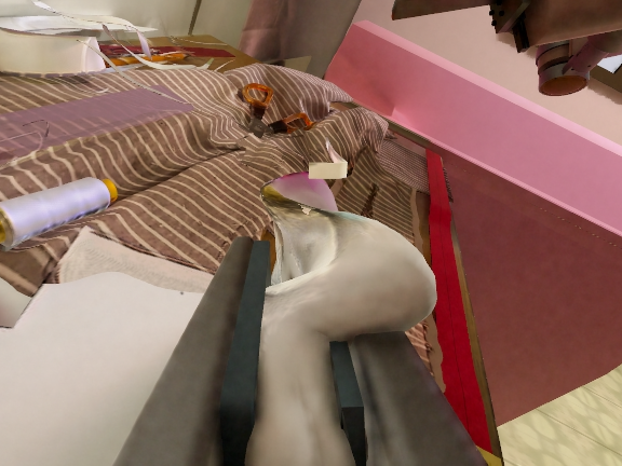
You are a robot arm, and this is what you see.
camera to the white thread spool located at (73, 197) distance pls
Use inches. 7.5
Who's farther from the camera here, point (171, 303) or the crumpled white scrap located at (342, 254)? point (171, 303)
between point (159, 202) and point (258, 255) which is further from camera point (159, 202)
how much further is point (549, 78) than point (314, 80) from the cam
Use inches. 3.1
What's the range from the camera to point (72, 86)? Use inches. 11.1
